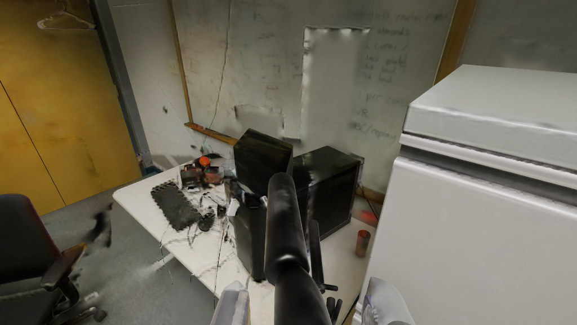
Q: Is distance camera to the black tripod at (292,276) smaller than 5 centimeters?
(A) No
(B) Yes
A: A
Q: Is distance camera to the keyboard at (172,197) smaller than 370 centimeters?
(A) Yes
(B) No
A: A
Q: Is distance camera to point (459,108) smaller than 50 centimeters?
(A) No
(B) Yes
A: B
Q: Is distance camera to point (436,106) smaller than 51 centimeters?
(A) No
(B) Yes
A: B
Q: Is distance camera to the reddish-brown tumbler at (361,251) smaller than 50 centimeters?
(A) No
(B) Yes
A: A
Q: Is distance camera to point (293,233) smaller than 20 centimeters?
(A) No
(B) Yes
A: B
